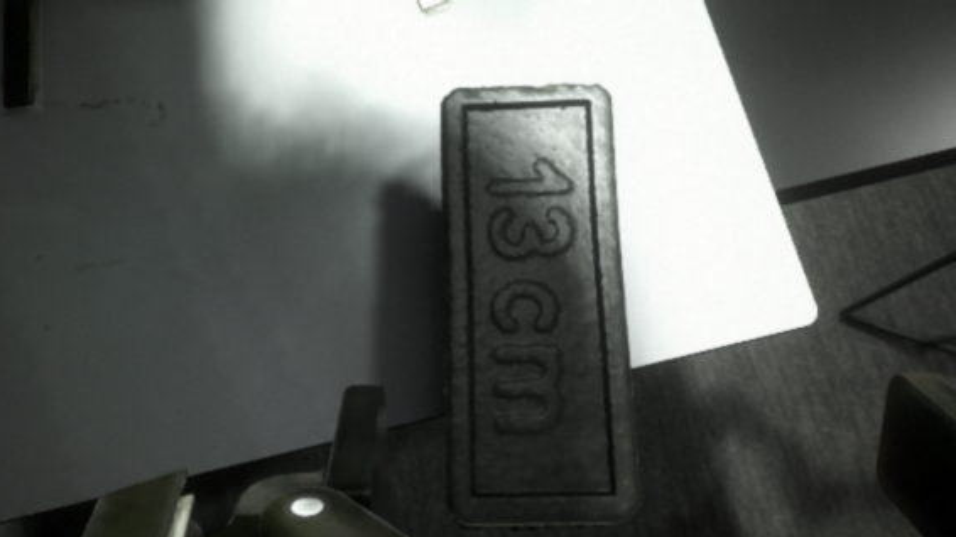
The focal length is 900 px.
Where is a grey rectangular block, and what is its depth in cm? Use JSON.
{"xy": [546, 384], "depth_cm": 24.3}
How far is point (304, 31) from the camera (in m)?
0.308
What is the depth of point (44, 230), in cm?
29.3
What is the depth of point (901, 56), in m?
0.355
